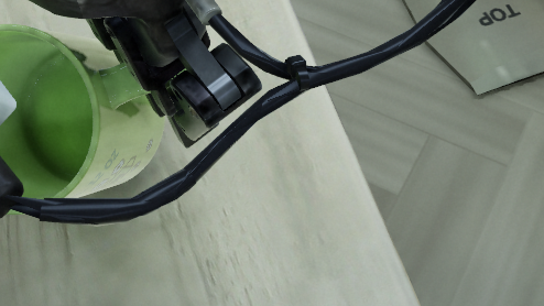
### Depth to point 531,19, please.
Options: 362 cm | 97 cm | 233 cm | 150 cm
150 cm

### How much more distant from the viewpoint is point 512,206 than point 88,249?
Options: 40 cm | 380 cm | 179 cm | 84 cm
84 cm

### What's the z-distance of point 191,112 from the camera?
Options: 15 cm | 29 cm
29 cm

### What's the depth of point 26,164 in this frame?
Options: 42 cm | 19 cm | 9 cm
42 cm

### Let me know the depth of point 356,287.
Options: 23 cm | 13 cm | 74 cm | 41 cm
41 cm

### Please report the distance between the lens and point 334,228.
Options: 25 cm | 15 cm | 43 cm | 74 cm
43 cm

### Give me the direct distance from point 334,228 to point 512,206.
Options: 324 cm | 48 cm | 91 cm | 171 cm
91 cm

